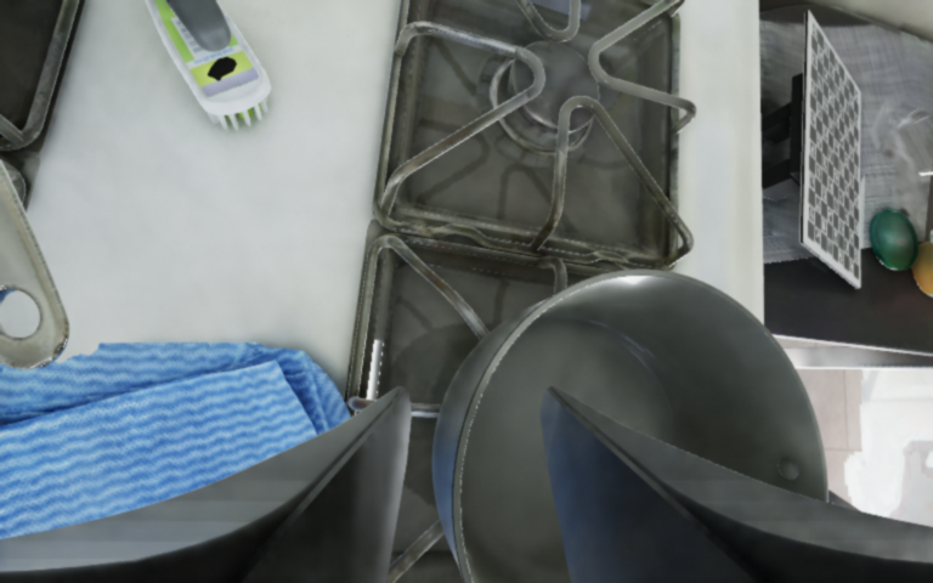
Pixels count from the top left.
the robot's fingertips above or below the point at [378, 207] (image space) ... below
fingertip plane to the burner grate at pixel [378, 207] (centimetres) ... 17.5
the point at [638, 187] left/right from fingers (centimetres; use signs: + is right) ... 13.3
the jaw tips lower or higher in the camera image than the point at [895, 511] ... higher
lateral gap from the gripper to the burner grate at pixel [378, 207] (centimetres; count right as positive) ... -5.6
